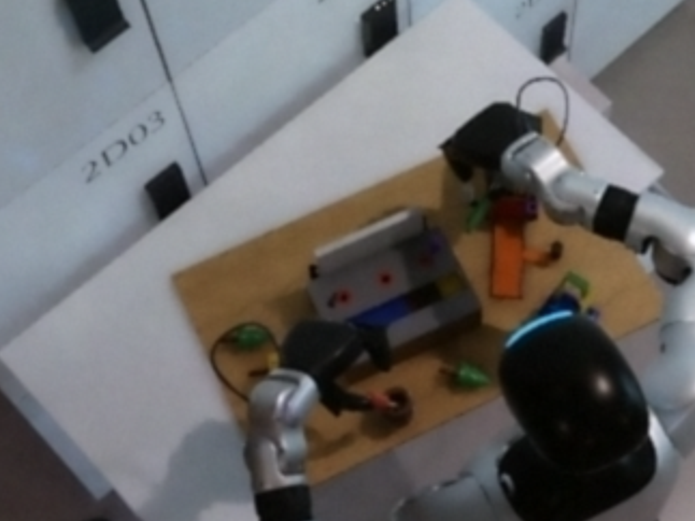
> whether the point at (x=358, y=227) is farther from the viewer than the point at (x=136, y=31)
Yep.
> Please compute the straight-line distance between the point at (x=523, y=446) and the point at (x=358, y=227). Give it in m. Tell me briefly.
~0.57 m
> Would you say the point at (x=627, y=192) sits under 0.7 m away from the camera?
Nope.
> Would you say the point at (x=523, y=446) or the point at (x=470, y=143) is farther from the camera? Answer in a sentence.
The point at (x=470, y=143), it's more distant.
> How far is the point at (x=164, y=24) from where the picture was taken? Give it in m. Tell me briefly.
Depth: 1.68 m.
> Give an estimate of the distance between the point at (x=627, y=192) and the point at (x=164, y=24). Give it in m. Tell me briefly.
~0.56 m
